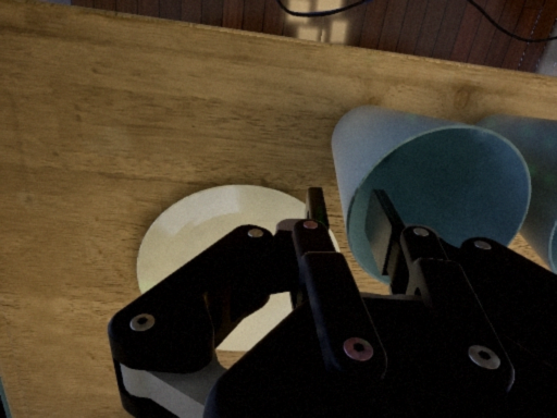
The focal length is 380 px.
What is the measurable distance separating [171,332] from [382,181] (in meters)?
0.23

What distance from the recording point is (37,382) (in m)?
0.38

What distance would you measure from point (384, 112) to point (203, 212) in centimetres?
15.5

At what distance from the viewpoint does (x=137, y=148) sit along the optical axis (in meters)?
0.28

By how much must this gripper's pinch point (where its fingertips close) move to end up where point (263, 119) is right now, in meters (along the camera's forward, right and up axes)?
(0.105, -0.041, 0.065)

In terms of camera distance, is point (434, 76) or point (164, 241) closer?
point (434, 76)

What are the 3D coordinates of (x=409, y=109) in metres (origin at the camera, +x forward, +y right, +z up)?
(0.282, 0.098, 0.075)

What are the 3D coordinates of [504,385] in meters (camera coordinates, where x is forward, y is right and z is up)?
(0.070, 0.042, -0.033)

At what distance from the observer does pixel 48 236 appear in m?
0.31

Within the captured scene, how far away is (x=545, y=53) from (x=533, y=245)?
4.147 ft

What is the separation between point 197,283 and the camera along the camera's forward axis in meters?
0.10

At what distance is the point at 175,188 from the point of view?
29.8 cm

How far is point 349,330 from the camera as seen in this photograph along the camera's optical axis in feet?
0.26

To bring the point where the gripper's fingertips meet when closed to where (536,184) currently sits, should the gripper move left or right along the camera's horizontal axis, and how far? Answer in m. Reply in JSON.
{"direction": "right", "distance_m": 0.108}

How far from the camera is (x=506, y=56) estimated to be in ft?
3.77

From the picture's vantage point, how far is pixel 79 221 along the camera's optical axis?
30.5cm

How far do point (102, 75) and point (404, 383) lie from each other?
0.866 feet

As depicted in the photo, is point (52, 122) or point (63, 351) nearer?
point (52, 122)

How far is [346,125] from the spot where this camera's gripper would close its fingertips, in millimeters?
95

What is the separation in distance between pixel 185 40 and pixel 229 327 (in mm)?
206

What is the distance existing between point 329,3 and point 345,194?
1039mm

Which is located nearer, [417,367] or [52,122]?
[417,367]

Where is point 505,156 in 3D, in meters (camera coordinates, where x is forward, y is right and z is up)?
(0.176, 0.106, 0.025)

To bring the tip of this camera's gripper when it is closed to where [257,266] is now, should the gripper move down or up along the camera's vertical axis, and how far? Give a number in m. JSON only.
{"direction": "down", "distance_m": 0.019}

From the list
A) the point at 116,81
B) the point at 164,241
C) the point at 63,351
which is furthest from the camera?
the point at 63,351

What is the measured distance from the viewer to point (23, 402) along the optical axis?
397 millimetres

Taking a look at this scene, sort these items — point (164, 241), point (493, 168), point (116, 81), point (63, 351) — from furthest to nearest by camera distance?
point (63, 351)
point (164, 241)
point (116, 81)
point (493, 168)
